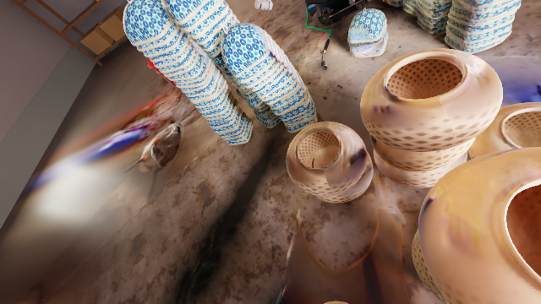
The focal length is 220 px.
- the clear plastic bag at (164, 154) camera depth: 199.9 cm
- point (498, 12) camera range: 103.0 cm
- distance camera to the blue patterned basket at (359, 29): 138.1 cm
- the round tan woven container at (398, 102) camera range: 63.1 cm
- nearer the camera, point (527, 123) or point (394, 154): Point (394, 154)
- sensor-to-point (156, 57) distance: 108.9 cm
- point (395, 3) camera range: 161.0 cm
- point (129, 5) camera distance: 94.4 cm
